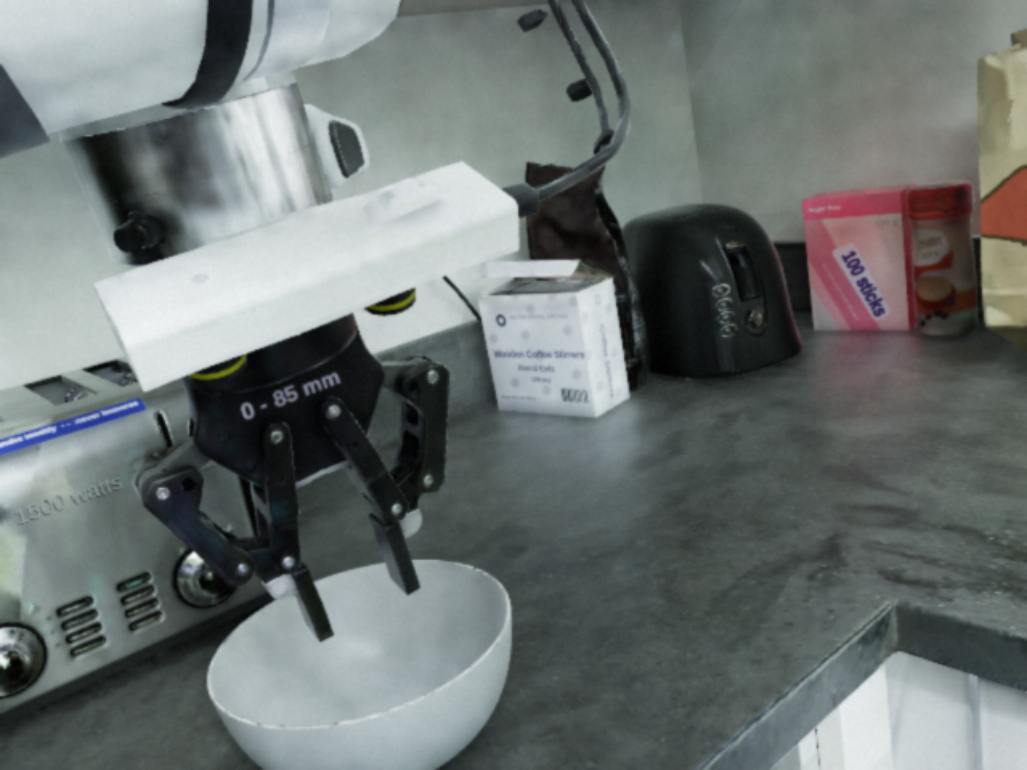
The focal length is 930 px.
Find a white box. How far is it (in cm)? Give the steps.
Location: (535, 355)
Endpoints: (540, 259), (561, 415)
Span in pixels = sqrt((561 - 540)^2 + (415 - 259)^2) = 157 px
True span: about 17.6 cm
Distance from the camera = focal length * true span / span in pixels = 930 * 17.6 / 157 = 104.3 cm
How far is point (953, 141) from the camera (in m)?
1.110
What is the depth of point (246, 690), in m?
0.542
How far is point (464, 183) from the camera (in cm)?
32.2
